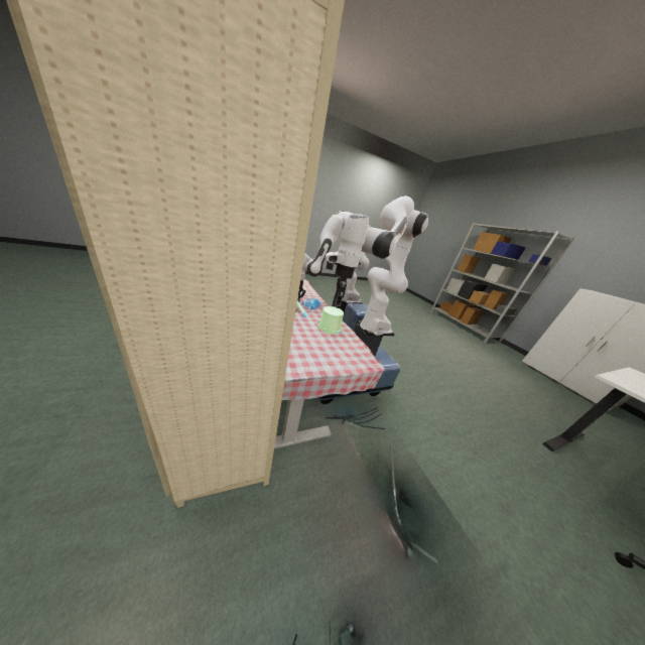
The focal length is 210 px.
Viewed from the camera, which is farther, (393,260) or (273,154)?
(393,260)

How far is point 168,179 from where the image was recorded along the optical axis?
40.9cm

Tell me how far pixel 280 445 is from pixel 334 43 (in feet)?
5.313

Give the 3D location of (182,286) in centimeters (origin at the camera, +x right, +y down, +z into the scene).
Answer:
(-34.7, -8.9, 51.1)

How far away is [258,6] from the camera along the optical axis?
1.133 ft

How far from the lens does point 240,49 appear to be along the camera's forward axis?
14.21 inches

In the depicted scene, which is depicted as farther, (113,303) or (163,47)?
(113,303)

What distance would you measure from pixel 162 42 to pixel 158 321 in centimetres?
51.9

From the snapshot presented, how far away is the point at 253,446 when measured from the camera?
0.933 metres

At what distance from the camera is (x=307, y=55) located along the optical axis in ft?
1.288

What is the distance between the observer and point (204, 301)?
546 millimetres

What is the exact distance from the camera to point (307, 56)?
0.393 meters

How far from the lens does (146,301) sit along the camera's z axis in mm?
499

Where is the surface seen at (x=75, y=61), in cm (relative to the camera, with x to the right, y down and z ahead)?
(-37.6, -39.6, 31.2)

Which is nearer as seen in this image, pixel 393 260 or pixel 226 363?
pixel 226 363

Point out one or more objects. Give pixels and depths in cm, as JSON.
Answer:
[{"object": "green bucket", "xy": [327, 323], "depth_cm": 119.6}, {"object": "folding screen", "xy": [220, 109], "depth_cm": 38.7}]

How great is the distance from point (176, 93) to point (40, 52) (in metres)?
0.167

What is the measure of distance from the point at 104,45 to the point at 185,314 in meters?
0.466
